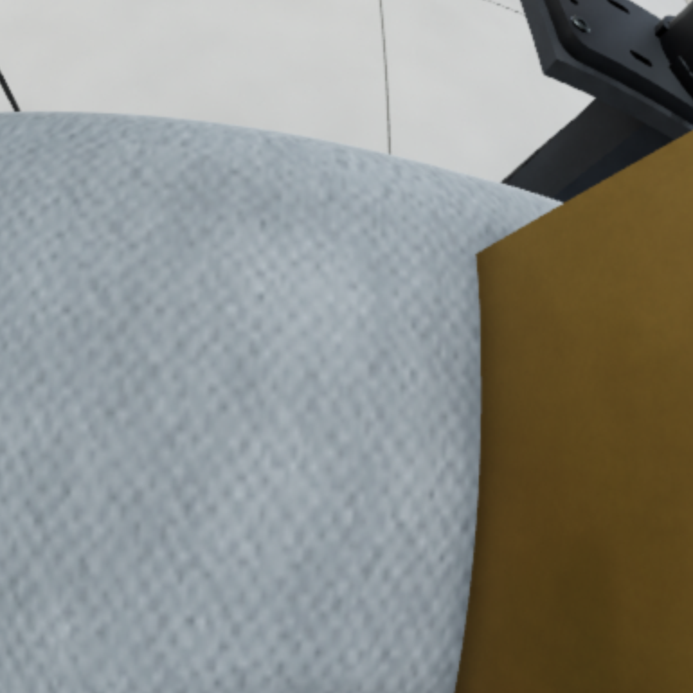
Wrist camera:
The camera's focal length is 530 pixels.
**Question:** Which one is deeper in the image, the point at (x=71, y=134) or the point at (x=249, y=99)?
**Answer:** The point at (x=249, y=99)

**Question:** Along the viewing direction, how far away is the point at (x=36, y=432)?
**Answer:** 0.114m

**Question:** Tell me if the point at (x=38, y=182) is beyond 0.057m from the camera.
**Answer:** Yep

